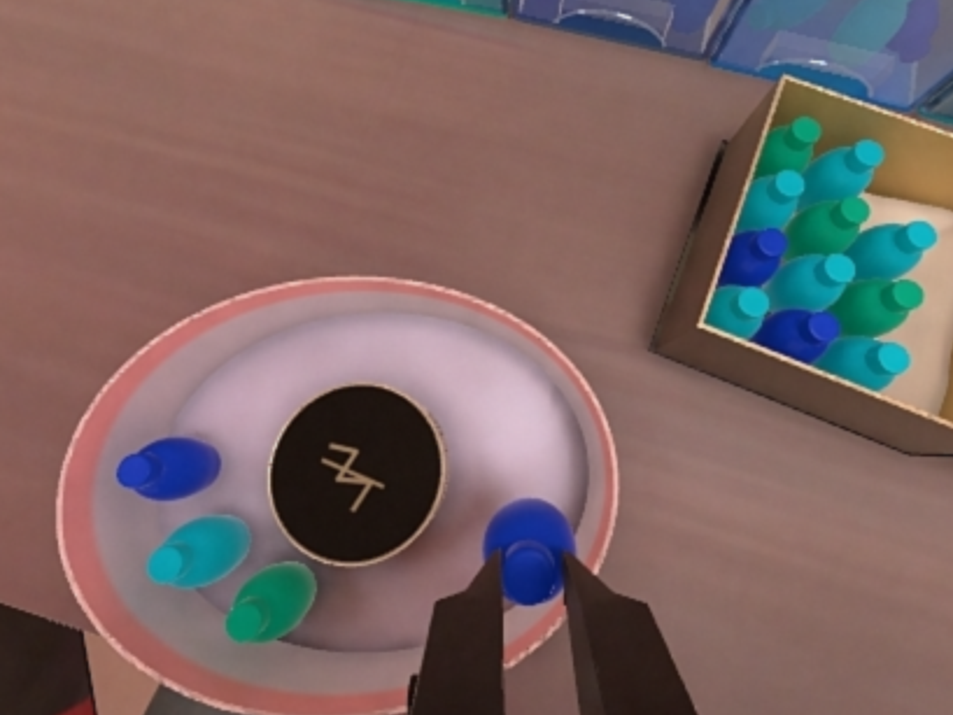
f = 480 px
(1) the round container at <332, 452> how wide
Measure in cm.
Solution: 7.4 cm.
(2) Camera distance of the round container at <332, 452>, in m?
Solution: 0.200 m.
